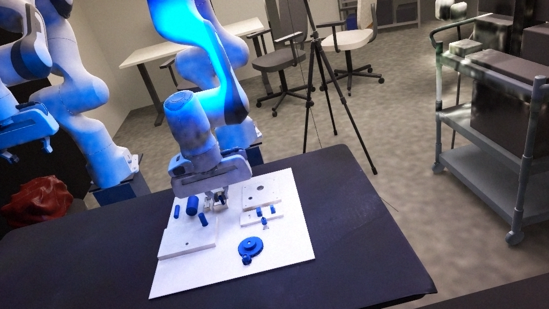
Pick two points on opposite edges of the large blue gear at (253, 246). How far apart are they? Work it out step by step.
Real span ≈ 6.2 cm
Endpoints: (238, 251), (263, 243)
Span in pixels = √((263 - 238)² + (251 - 243)²) = 26 px
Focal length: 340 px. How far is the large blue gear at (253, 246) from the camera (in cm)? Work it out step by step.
Depth = focal length · real span / span in pixels = 340 · 6.2 / 26 = 81.1 cm
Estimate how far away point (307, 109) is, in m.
2.185
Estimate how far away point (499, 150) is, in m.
1.452
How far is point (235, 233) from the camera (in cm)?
88.8
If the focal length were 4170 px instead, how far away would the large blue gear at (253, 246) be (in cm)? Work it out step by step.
Depth = focal length · real span / span in pixels = 4170 · 6.2 / 26 = 994.4 cm
